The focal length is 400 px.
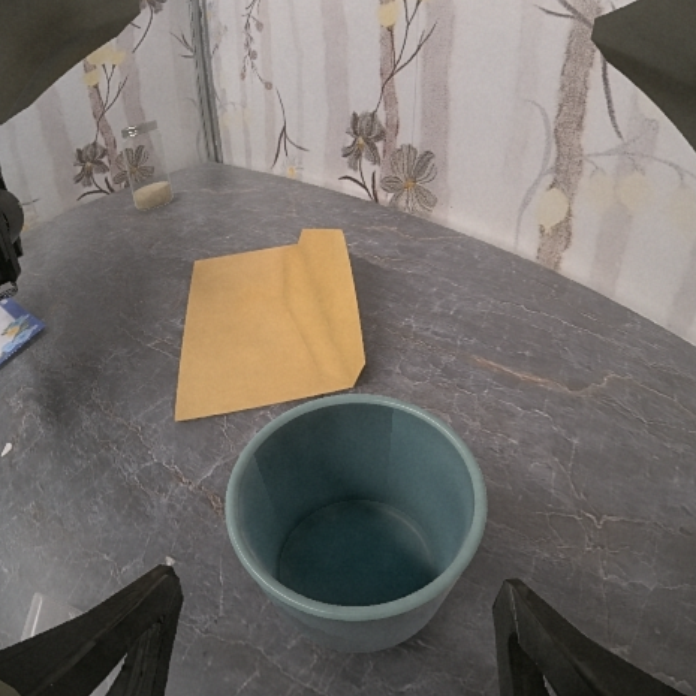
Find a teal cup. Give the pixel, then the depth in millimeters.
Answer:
(398, 485), 157 millimeters

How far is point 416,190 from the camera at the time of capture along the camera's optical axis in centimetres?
50.5

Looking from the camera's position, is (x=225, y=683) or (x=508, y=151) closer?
(x=225, y=683)

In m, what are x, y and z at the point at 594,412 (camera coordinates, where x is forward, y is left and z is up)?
(0.213, -0.155, -0.040)

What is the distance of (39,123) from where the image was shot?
561 mm

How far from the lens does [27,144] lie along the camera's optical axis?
56.4 centimetres

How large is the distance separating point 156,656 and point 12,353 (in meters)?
0.35

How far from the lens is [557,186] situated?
1.172 ft

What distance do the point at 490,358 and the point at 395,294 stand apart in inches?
3.97

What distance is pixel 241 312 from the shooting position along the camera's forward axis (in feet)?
1.00

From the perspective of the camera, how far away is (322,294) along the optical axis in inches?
12.22

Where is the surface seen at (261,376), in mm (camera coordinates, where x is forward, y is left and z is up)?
(247, 55, -18)

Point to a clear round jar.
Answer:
(150, 186)

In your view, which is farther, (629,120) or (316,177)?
(316,177)

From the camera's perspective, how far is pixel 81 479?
0.18 metres

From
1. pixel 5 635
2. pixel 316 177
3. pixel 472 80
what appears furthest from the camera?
pixel 316 177

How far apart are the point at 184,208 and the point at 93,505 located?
48.7 cm

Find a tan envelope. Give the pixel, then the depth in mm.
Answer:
[250,315], 301 mm

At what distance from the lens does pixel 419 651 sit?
0.12 metres

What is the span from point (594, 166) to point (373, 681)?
0.44 metres
